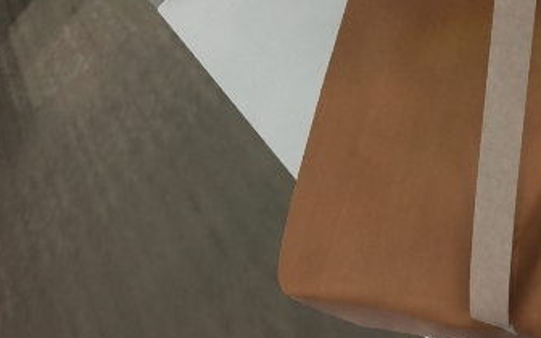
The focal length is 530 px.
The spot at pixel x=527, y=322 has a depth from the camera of 6 inches.
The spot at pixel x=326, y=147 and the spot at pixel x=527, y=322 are 4 inches apart.
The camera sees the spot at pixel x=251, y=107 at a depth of 19 inches.
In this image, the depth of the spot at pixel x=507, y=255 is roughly 6 inches.
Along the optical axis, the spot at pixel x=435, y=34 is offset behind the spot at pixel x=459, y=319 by 2 inches.
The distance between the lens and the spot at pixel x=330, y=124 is 9 inches.
